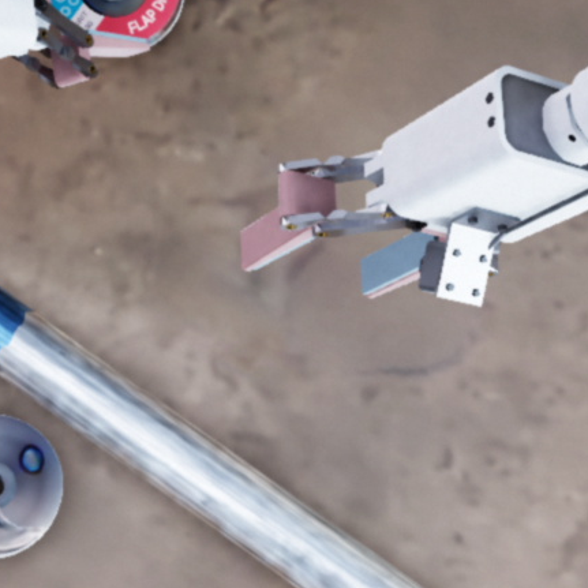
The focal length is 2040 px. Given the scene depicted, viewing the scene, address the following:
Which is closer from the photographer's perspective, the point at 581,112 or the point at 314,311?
the point at 581,112

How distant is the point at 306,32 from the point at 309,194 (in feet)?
1.36

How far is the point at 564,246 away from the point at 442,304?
0.09 meters

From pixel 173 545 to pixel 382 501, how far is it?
134mm

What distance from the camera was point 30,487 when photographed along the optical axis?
1.24 meters

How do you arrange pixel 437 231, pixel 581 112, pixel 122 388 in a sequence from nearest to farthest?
pixel 581 112 < pixel 437 231 < pixel 122 388

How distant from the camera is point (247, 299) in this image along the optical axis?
51.26 inches

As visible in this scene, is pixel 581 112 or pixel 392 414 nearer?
pixel 581 112

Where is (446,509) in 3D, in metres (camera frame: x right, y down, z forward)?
(0.097, 0.136, 1.285)

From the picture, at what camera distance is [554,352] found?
1.32 metres

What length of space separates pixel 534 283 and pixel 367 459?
0.531 ft

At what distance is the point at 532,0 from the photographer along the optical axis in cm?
137.4

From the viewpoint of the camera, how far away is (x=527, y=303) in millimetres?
1323

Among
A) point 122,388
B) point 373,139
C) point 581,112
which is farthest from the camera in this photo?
point 373,139

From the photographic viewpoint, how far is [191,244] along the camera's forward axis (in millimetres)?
1306

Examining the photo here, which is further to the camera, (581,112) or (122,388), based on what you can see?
(122,388)

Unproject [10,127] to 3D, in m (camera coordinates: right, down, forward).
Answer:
(-0.182, -0.107, 1.311)

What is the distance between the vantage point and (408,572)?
4.174ft

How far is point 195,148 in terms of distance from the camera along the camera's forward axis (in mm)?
1322

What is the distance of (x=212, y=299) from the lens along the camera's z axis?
1.30 meters

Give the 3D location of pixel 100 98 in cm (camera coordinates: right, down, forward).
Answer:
(-12.5, -12.6, 132.2)

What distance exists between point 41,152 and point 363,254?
0.712 feet

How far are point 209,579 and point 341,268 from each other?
21.8cm
